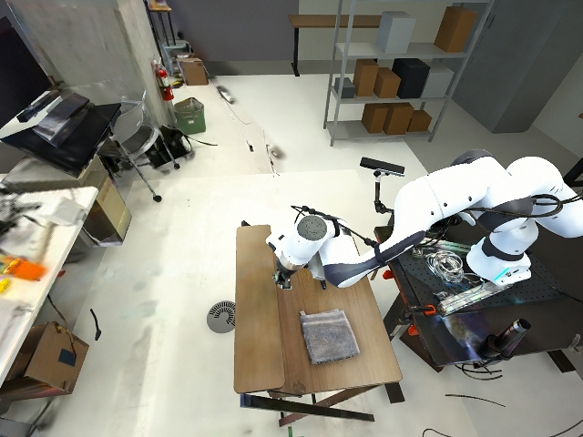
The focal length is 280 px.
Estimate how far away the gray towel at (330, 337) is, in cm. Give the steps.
Real size ≈ 16.9 cm
Edge pixels: (324, 312), (336, 360)
Size in pixels = sqrt((336 - 324)^2 + (360 - 312)^2) = 49 px
Distance = focal length * real size / size in pixels = 280 * 16.9 / 49 = 96.6 cm
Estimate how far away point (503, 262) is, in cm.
97.7
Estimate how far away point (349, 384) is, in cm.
91.5
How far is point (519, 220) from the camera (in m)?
0.613
